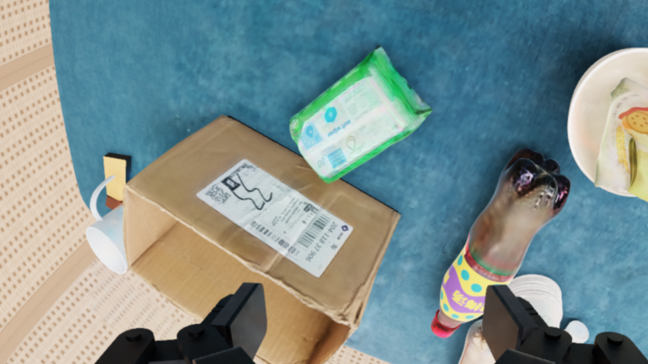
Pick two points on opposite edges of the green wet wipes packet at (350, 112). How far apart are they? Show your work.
Physical size ≈ 7.5 cm
Opposite edges: (330, 87), (382, 151)
Size in the image = √((382 − 330)² + (151 − 87)²) = 82 px
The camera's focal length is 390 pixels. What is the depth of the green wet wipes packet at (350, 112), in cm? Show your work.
Depth = focal length × physical size ÷ size in the image = 390 × 7.5 ÷ 82 = 35.7 cm
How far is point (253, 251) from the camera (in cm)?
31.7
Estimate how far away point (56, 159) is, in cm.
75.6
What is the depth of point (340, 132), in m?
0.350
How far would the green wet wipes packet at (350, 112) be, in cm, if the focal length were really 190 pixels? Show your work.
Depth = focal length × physical size ÷ size in the image = 190 × 7.5 ÷ 82 = 17.4 cm
